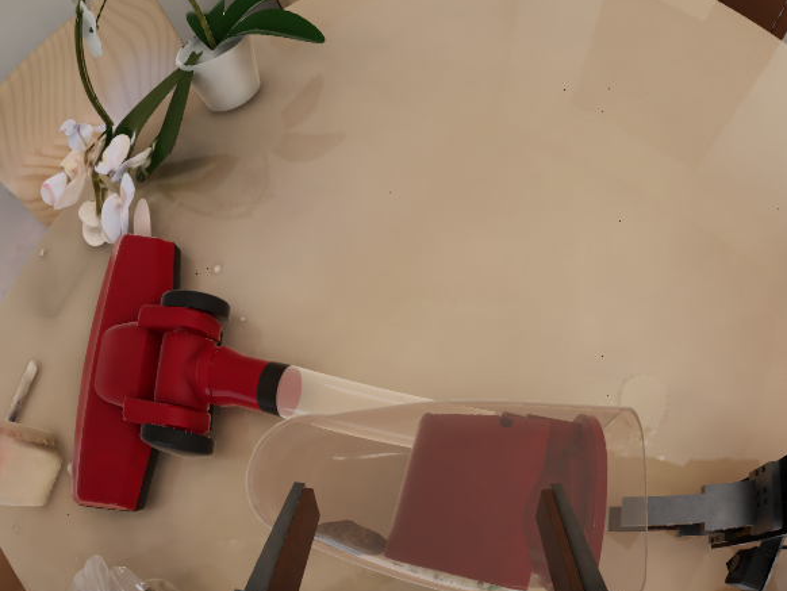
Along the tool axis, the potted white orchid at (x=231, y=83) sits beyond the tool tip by 12 in.
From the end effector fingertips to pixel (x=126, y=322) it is 11 in.
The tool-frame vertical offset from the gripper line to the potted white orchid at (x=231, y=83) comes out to 8 in up.
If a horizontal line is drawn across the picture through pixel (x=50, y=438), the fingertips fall below it.
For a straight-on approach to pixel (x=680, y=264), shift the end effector 9 in to the right and 1 in up.
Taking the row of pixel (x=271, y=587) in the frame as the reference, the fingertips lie above it.
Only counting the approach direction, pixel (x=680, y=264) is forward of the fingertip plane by 8 in.
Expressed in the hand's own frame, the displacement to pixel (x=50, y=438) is 14 in to the left, 4 in down and 3 in forward.
